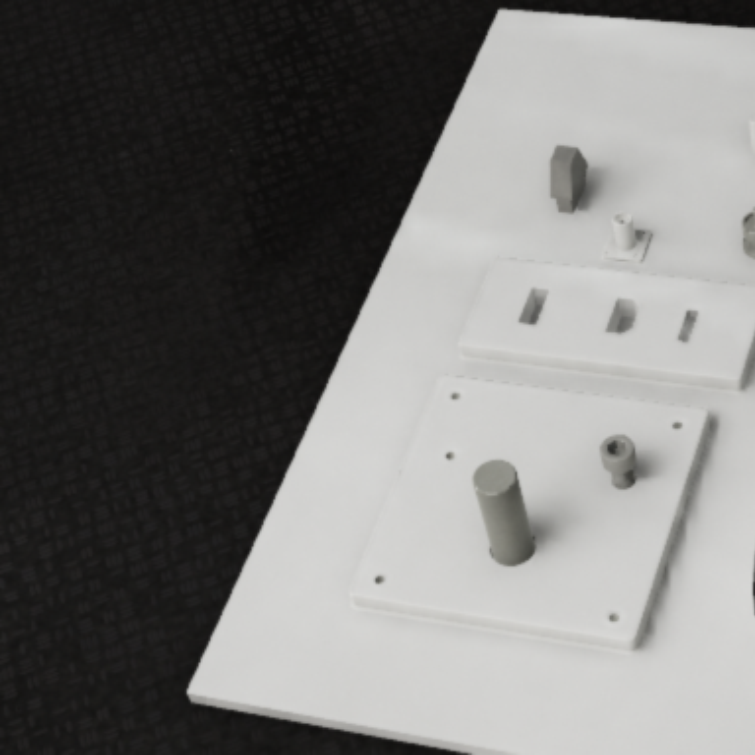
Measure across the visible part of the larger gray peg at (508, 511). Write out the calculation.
Actual span: about 1.6 cm
Endpoints: (481, 519), (524, 507)
Span in the image = sqrt((524 - 481)^2 + (519 - 507)^2) = 45 px
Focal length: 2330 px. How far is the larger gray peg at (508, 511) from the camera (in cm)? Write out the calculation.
Distance from the camera = focal length * actual span / span in the image = 2330 * 1.6 / 45 = 82.8 cm
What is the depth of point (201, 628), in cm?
88.0
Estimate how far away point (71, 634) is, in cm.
88.8
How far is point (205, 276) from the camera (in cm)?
100.6
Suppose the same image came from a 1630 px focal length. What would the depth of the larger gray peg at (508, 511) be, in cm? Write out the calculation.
Distance from the camera = focal length * actual span / span in the image = 1630 * 1.6 / 45 = 58.0 cm
